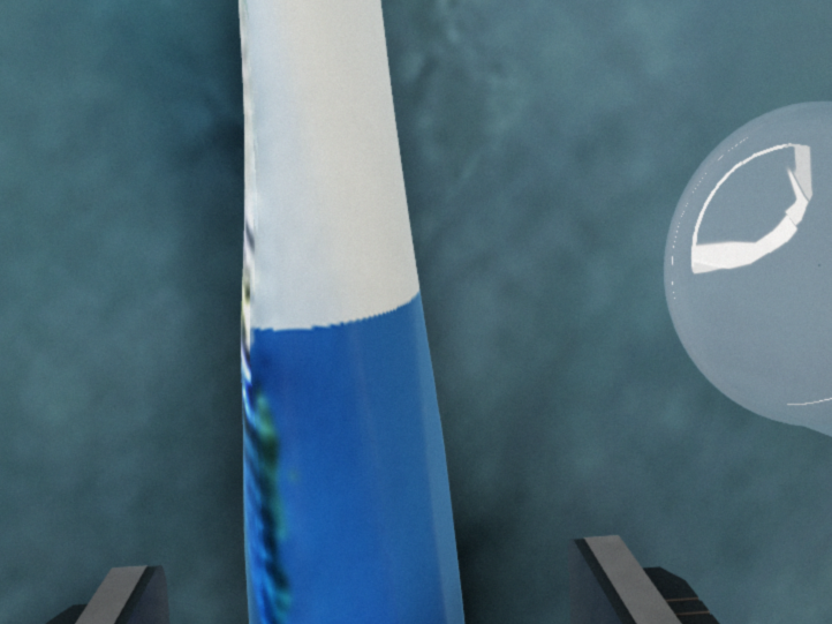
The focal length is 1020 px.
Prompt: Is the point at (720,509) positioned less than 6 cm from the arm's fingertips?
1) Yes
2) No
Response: 2) No

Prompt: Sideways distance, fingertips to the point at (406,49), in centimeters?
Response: 0.6 cm right

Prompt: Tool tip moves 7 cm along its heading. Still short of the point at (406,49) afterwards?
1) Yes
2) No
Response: 2) No

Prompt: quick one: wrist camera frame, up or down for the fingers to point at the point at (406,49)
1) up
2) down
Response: 1) up

